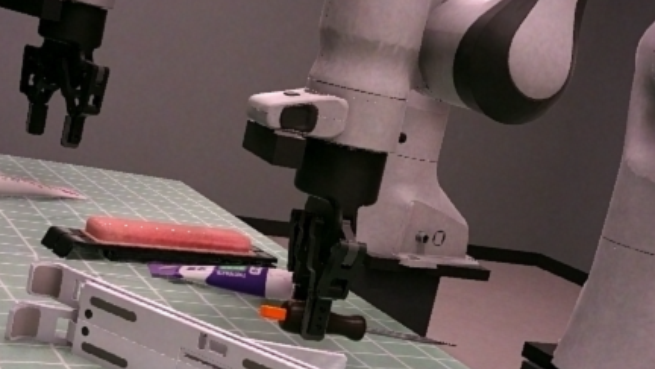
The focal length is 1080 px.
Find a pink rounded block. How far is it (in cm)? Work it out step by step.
Location: (137, 230)
Edges: (84, 226), (251, 243)
Size in pixels = √((251 − 84)² + (243 − 226)²) = 168 px
Actual size ≈ 19.7 cm
Depth = focal length × actual size ÷ size in pixels = 1080 × 19.7 ÷ 168 = 126.6 cm
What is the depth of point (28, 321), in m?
0.842
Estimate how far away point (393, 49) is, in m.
0.889
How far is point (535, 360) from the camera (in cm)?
114.9
